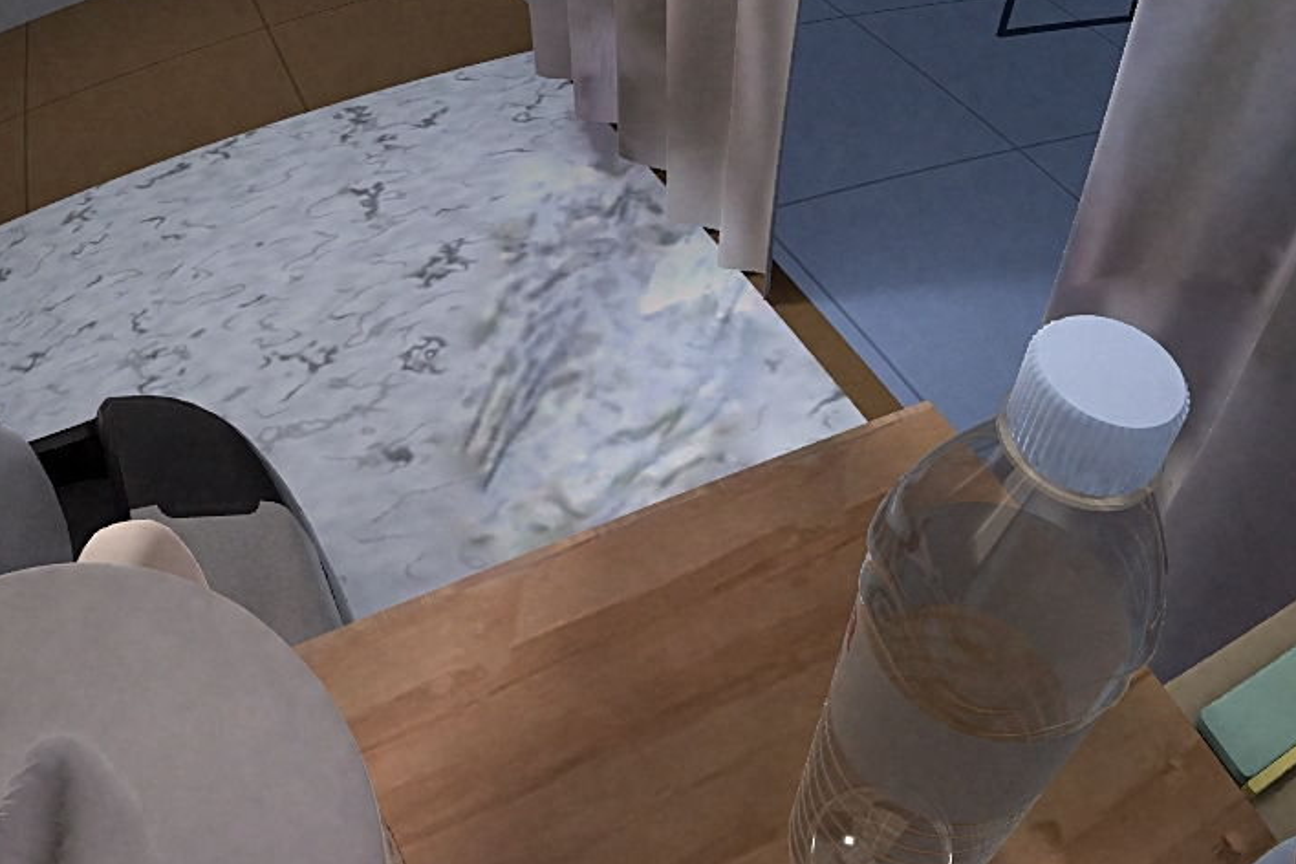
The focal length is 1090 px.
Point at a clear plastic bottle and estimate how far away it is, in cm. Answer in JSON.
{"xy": [989, 669], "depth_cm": 20.4}
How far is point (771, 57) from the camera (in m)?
1.33
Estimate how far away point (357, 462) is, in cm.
140.4
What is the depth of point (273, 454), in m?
1.41
